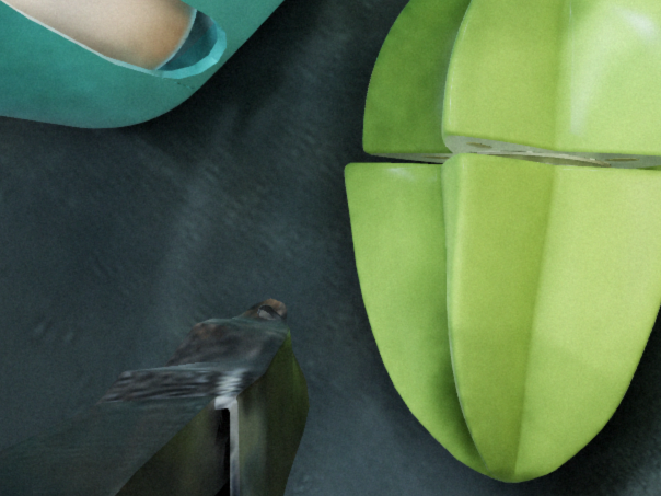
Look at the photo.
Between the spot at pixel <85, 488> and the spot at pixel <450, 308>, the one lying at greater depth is the spot at pixel <450, 308>.
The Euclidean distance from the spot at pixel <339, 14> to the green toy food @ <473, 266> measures 77 millimeters.
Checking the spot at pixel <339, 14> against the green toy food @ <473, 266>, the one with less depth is the green toy food @ <473, 266>.
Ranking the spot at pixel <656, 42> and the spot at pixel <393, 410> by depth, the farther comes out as the spot at pixel <393, 410>.
